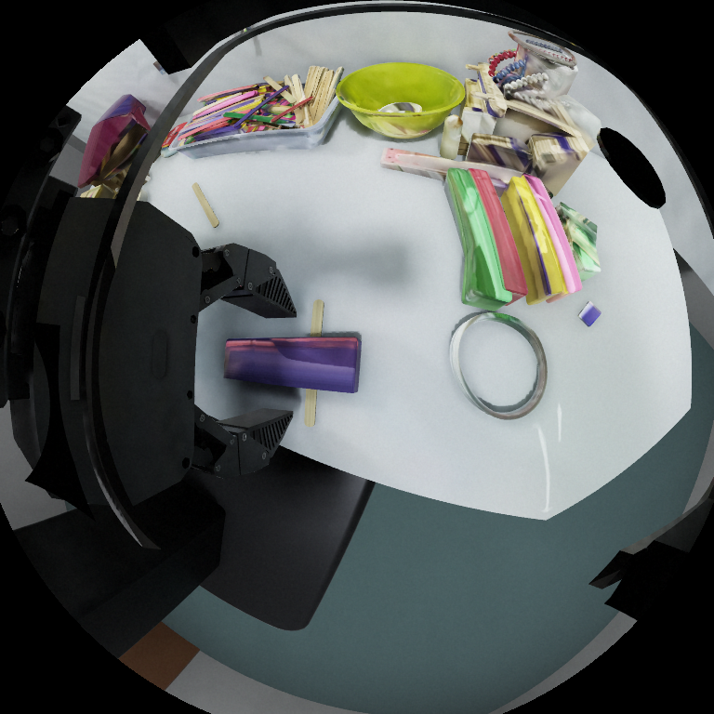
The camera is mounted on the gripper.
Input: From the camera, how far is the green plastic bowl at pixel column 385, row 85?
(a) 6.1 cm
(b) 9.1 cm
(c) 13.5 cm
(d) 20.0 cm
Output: d
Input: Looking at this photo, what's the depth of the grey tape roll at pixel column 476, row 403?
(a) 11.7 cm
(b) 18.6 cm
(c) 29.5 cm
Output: b
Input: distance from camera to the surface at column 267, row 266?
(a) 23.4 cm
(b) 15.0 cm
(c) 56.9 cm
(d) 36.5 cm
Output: b
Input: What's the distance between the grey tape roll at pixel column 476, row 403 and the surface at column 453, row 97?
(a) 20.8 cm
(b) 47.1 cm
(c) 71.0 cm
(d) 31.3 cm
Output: d
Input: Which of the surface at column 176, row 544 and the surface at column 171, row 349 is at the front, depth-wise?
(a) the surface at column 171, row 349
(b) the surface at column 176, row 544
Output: a
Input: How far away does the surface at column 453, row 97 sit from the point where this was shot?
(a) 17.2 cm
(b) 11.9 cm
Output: a
